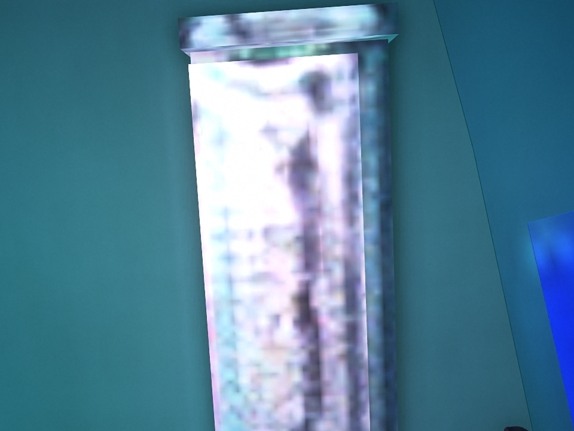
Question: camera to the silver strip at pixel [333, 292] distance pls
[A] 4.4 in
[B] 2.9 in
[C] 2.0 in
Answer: A

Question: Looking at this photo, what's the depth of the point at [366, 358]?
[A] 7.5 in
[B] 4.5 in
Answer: B

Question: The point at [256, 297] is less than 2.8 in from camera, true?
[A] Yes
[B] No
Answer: B

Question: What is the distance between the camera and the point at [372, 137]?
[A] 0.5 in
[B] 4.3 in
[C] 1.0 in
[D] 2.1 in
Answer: B

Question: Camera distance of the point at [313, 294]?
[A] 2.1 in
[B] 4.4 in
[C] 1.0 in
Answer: B

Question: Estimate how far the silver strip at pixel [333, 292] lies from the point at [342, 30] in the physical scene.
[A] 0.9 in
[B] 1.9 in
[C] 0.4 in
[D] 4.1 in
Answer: B

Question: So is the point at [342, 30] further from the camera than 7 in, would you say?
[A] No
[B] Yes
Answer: A

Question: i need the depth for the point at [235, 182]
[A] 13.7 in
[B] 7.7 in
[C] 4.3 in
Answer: C

